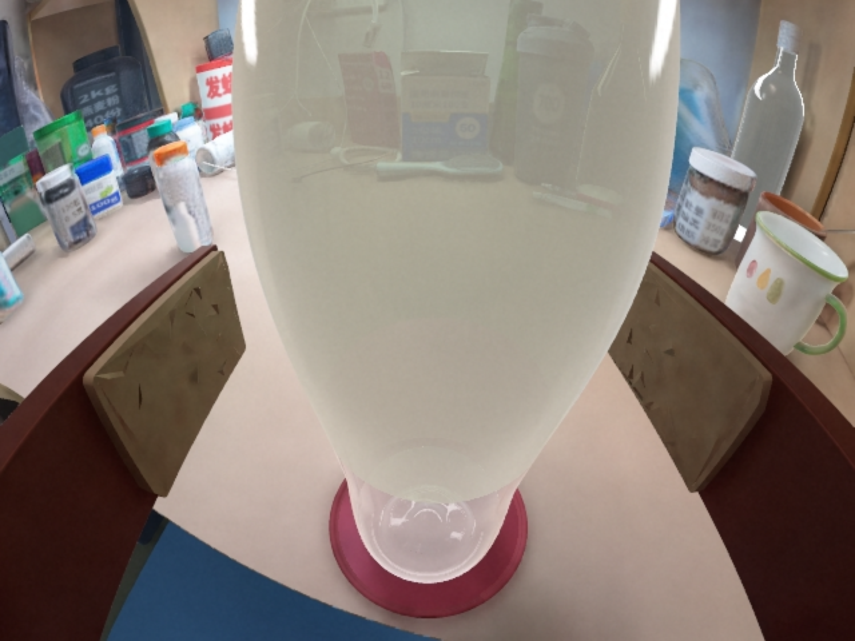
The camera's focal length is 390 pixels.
(1) Is the glass jar located at (712, 208) less than 300 mm away from the gripper tips or not?
Solution: no
(2) From the wrist camera view, how far is the white mug from the fingertips, in millimeters? Use a full sentence.
Solution: From the end effector fingertips to the white mug it is 297 mm.
(3) Is the spot at (706, 253) right of the gripper or left of it? Use a full sentence.
Solution: Relative to the gripper, the spot at (706, 253) is on the right.
(4) If the gripper moves 300 mm in the direction it points, is it still short of the spot at (189, 188), or not?
Solution: no
(5) Teleop check — nudging the hand 100 mm forward, would it still be short of the spot at (189, 229)?
Solution: yes
(6) The spot at (706, 253) — how far ahead of the fingertips along the approach axis, in millimeters? Use a full sentence.
Solution: Moving straight along its axis, the tool tip reaches the level of the spot at (706, 253) after 271 mm.
(7) For alignment with the spot at (189, 188), what lateral step should the arm take, in millimeters? Use a full sentence.
Solution: The TCP must translate sideways to align with the spot at (189, 188), by 215 mm left.
